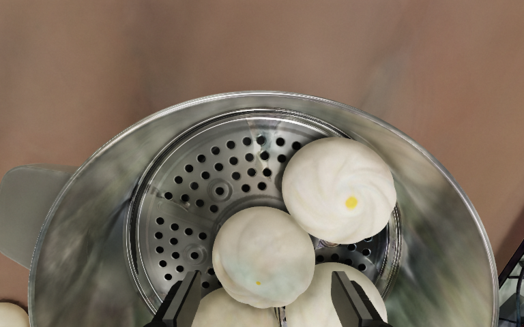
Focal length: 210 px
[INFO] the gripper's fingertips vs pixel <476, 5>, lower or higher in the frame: lower
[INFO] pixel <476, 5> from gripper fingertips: 42.1 cm
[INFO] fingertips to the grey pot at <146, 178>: 12.2 cm
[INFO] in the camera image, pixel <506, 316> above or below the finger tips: below
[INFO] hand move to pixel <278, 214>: 1.0 cm to the right, 3.8 cm up, 1.7 cm forward
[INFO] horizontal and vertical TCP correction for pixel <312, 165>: 3.1 cm to the right, 7.6 cm up
